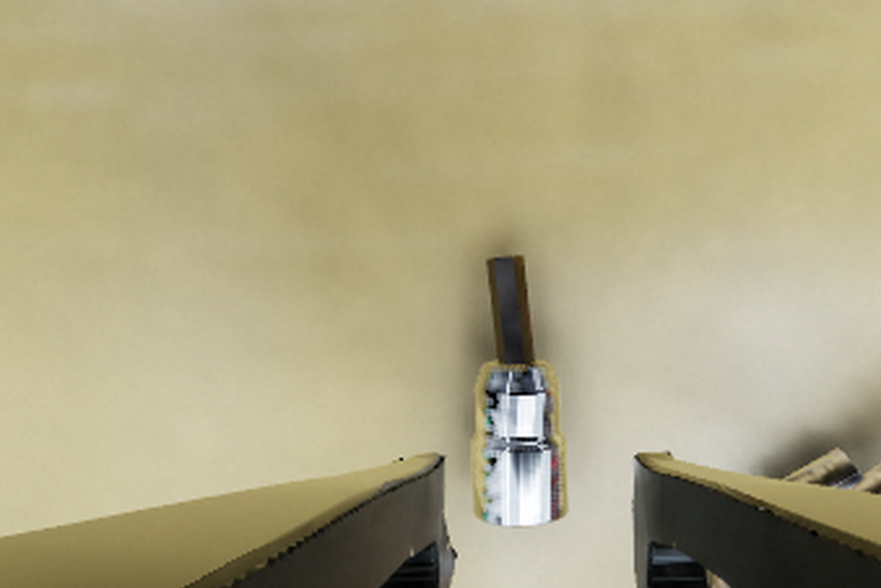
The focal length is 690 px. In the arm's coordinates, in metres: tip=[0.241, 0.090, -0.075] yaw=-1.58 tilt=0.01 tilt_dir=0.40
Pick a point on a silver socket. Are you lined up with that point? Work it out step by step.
Silver socket: at (528, 477)
Going straight down, the gripper lands at: (536, 452)
Gap right in the image ≈ -0.002 m
Gap up in the image ≈ -0.003 m
Image right, in the arm's axes = (cos(yaw), sin(yaw)) = (cos(-1.58), sin(-1.58)) = (-0.009, -1.000)
Image up, in the arm's axes = (-sin(yaw), cos(yaw)) = (1.000, -0.009)
Move = gap right · image right + gap up · image up = -0.002 · (-0.009, -1.000) + (-0.003) · (1.000, -0.009) = (-0.003, 0.002) m
New position = tip + move = (0.241, 0.090) + (-0.003, 0.002) = (0.238, 0.092) m
Distance to move = √((-0.003)² + 0.002²) = 0.004 m
Lined up (within 0.02 m)? 0.004 < 0.02, so yes
